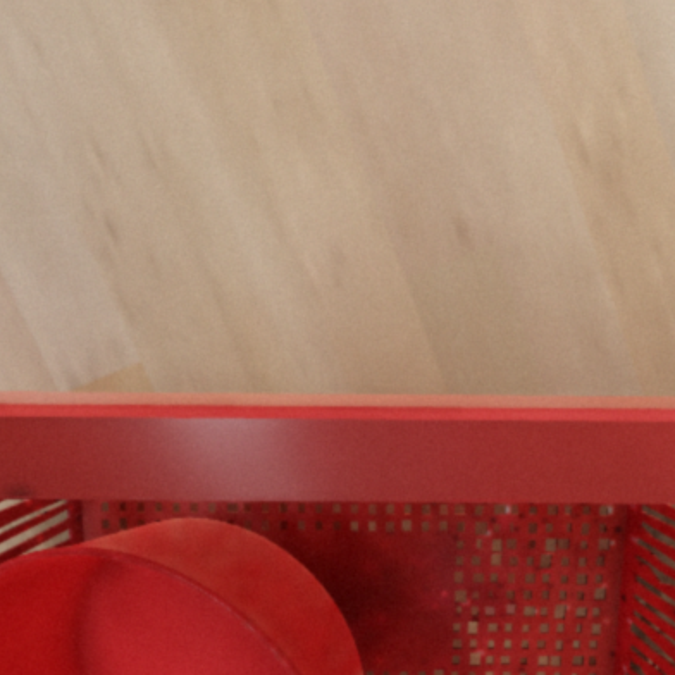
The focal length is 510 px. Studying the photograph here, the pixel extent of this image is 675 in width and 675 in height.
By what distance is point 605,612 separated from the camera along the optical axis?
184mm

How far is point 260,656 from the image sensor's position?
145 mm

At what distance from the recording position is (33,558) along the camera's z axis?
11.2 cm

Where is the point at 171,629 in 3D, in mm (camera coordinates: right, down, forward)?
(-52, 93, 153)

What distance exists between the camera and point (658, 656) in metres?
0.162

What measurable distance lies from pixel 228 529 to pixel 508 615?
4.84 inches

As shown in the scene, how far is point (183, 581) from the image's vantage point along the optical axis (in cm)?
10.2

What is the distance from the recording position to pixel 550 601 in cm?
18.6

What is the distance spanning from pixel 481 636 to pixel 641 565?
0.219ft

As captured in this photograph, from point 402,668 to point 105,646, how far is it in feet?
0.364

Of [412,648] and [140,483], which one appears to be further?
[412,648]

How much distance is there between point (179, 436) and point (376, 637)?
0.600 ft

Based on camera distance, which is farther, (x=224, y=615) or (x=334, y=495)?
(x=224, y=615)

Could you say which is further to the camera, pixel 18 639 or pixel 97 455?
pixel 18 639

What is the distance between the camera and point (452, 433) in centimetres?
4.6

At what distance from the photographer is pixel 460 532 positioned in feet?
0.614

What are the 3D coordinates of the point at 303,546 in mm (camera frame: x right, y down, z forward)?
(-13, 83, 190)

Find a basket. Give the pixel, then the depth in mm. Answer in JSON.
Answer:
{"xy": [396, 589], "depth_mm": 189}
